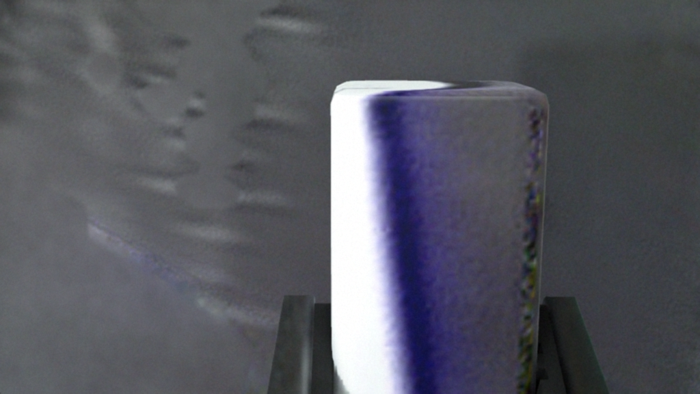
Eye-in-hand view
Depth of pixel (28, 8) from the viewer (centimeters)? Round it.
Roughly 18 cm from the viewpoint.
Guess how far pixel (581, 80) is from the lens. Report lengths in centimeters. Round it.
18 cm, roughly.
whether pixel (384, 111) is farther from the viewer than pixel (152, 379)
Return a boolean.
false
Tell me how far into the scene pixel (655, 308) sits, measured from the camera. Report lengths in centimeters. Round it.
Depth: 20 cm.
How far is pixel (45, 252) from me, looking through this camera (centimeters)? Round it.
Its depth is about 19 cm.
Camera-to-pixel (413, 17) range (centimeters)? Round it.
Pixel (413, 17) sits about 18 cm away.
